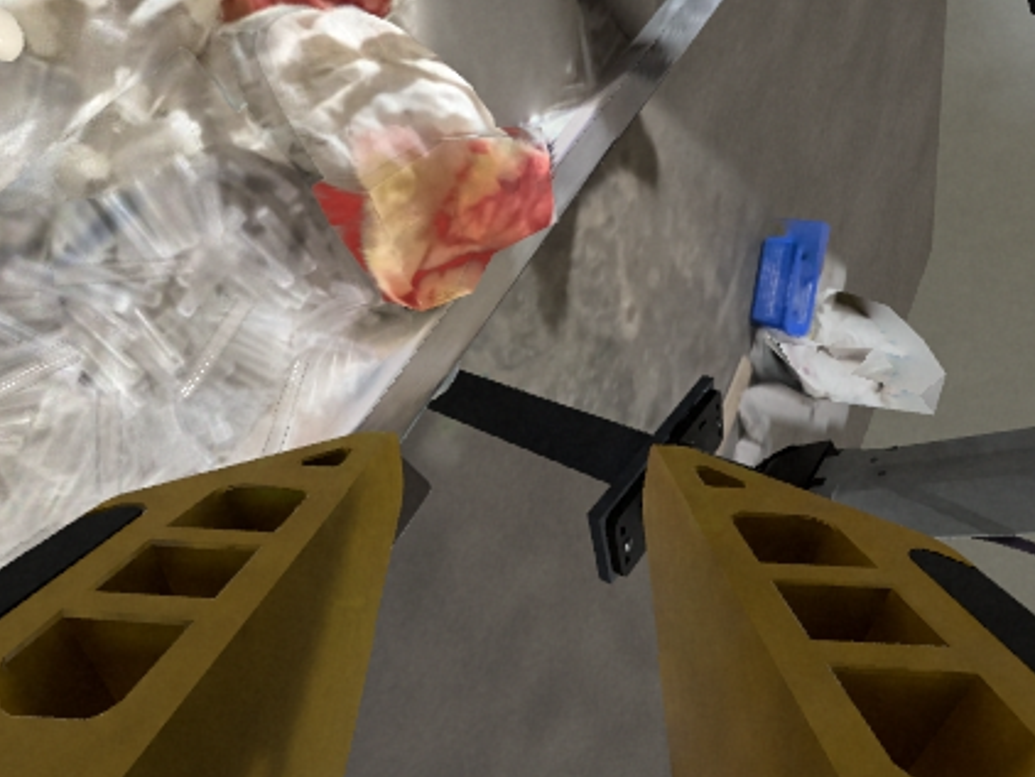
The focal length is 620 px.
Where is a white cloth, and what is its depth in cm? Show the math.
Position in the image: (381, 113)
Edges: (282, 108), (440, 56)
Apparent size = √((440 − 282)² + (108 − 56)²) = 166 px
Real size ≈ 6.9 cm
Distance from the camera = focal length × real size / apparent size = 620 × 6.9 / 166 = 25.8 cm
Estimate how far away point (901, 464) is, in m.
0.42
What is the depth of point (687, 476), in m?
0.08
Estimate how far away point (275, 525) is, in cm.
7.7
